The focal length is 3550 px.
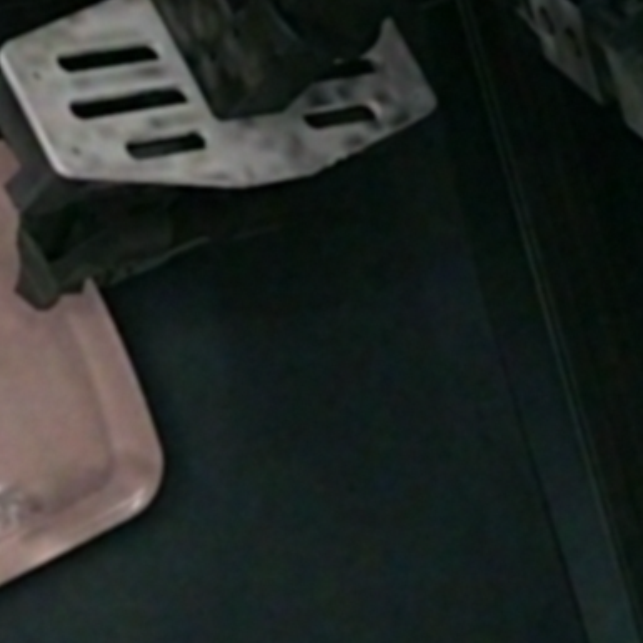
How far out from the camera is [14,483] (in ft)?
3.511

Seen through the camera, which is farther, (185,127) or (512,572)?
(512,572)

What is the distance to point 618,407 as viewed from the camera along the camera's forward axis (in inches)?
42.40

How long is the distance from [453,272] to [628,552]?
108mm

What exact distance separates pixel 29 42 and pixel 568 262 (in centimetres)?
20.3

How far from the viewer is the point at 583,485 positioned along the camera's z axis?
1.084 meters

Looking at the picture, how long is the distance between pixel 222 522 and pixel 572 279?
131mm

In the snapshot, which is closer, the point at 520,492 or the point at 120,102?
the point at 120,102

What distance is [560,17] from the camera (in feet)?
2.691

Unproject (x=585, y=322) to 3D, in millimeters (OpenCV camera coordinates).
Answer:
(81, 0, 1085)

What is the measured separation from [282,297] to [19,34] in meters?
0.115

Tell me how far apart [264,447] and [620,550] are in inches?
4.43

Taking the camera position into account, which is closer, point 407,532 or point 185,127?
point 185,127

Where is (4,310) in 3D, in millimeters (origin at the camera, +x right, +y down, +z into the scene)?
(-97, -3, 1087)

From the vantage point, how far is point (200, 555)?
1.070 m

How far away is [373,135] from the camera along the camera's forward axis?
1.036 metres

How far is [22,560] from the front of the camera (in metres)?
1.051

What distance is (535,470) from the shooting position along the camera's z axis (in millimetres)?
1084

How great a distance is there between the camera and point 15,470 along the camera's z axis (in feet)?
3.516

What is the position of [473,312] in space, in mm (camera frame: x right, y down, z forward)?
(47, -3, 1098)

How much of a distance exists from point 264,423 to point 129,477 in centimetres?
4.8
